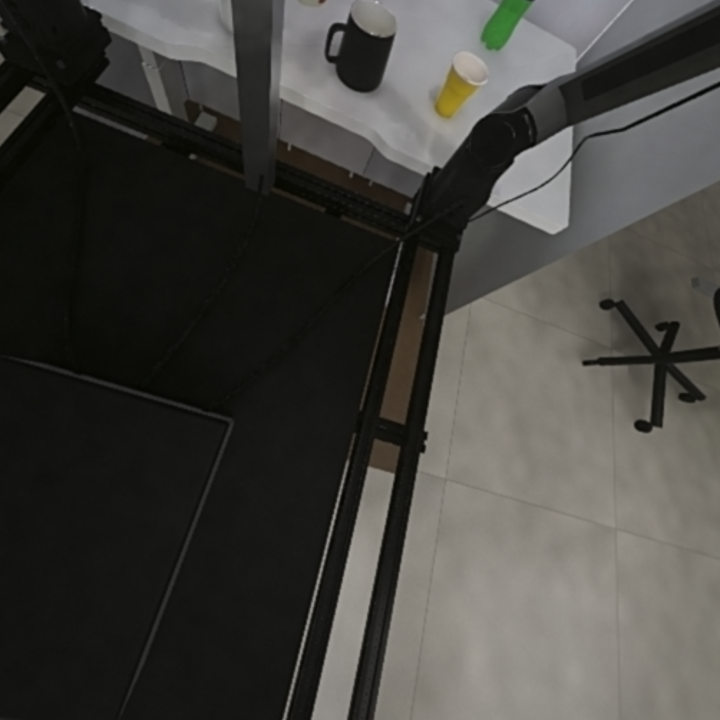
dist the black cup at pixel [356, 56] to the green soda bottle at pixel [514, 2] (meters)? 0.399 m
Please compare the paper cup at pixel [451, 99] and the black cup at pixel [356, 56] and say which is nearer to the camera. the black cup
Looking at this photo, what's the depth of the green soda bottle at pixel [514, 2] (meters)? 0.542 m
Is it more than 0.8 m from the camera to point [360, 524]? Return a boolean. true
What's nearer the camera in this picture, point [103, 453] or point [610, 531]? point [103, 453]
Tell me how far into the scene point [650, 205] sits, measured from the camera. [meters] 0.533 m
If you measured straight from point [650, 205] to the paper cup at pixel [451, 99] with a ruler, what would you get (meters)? 0.396 m
